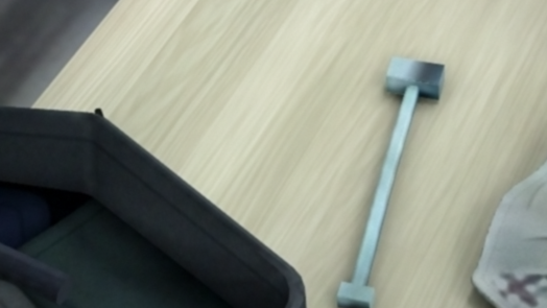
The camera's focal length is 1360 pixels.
distance from camera to the surface at 263,104	44in
the surface at 231,88 z distance from camera	45in
Distance (the surface at 263,104, the surface at 306,230)	5in
the surface at 525,274 depth	38in
camera-to-surface at 306,230 distance	41in
3D dist the surface at 252,286 to the surface at 525,274	14in
